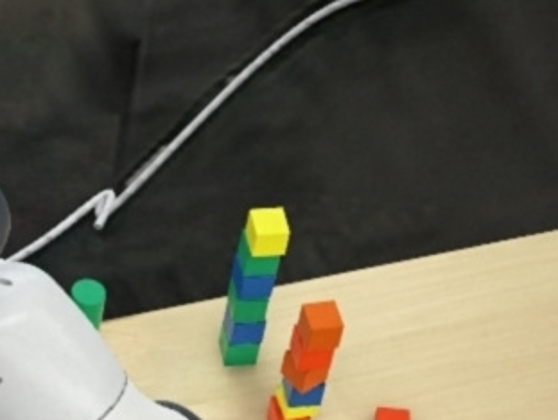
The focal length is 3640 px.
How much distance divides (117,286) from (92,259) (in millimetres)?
51

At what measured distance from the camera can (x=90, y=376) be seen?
2390 millimetres

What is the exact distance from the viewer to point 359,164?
4.605m

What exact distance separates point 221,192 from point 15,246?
11.04 inches

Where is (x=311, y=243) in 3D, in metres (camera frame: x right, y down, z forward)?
(0.040, 0.041, 4.503)

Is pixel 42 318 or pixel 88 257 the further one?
pixel 88 257

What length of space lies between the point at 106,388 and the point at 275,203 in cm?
214.6

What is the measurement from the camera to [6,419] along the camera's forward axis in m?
2.379

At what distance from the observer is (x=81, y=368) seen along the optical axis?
238.5cm

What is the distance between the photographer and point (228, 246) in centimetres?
447.9

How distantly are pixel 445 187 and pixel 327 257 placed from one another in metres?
0.205

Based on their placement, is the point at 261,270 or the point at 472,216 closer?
the point at 261,270

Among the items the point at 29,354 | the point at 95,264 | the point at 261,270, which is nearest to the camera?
the point at 29,354

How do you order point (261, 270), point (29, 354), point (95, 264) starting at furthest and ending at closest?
point (95, 264) > point (261, 270) > point (29, 354)

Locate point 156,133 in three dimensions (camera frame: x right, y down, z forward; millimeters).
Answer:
(-154, -96, 4588)

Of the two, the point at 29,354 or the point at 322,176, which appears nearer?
the point at 29,354

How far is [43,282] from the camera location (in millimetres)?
2390

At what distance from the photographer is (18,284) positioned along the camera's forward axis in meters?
2.379

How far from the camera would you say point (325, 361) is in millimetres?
3081

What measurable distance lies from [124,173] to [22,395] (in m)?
2.170

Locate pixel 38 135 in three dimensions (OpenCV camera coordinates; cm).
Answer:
(-30.1, -9.3, 455.6)

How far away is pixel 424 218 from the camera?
4.560 meters

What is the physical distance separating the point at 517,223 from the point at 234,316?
1459 mm
